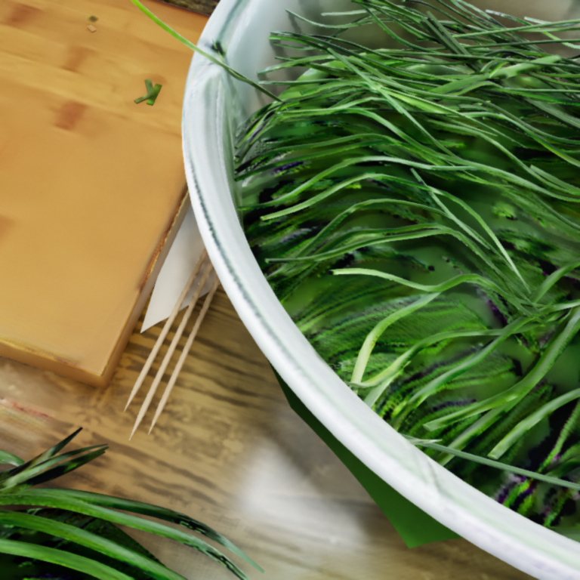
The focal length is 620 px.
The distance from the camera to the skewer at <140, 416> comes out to 29 cm.
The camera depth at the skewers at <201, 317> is 32 cm.
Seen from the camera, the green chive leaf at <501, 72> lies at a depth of 32 cm.
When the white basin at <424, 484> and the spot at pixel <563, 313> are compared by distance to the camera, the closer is the white basin at <424, 484>.
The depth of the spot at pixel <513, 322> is 27 cm.
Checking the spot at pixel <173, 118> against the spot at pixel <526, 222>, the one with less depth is the spot at pixel <526, 222>.
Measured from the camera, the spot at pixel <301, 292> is 27 cm away.
